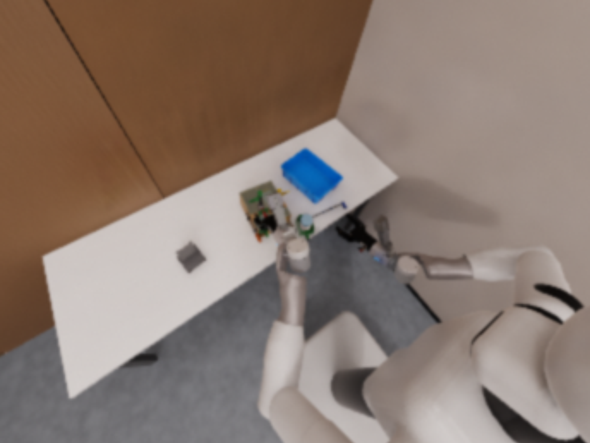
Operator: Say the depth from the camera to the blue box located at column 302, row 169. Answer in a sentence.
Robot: The camera sees the blue box located at column 302, row 169 at a depth of 1.231 m.
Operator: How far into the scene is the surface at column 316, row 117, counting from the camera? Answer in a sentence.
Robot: The estimated depth of the surface at column 316, row 117 from the camera is 1.304 m.
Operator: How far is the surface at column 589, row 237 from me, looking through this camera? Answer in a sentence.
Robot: The surface at column 589, row 237 appears at a camera distance of 0.829 m.
